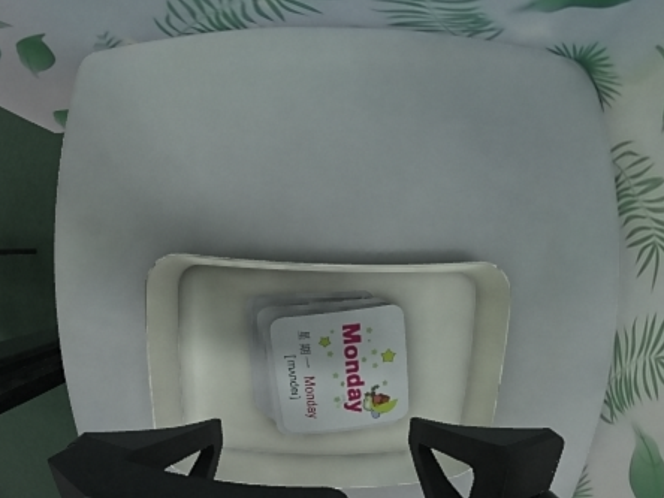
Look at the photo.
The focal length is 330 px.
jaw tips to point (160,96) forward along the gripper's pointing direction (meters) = 0.124
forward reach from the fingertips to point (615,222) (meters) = 0.123
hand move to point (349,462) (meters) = 0.030 right; 0.102 down; 0.108 forward
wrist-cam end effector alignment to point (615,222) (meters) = 0.333 right; 0.098 up
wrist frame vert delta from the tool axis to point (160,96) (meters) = 0.217 up
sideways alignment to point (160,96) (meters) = 0.140 left
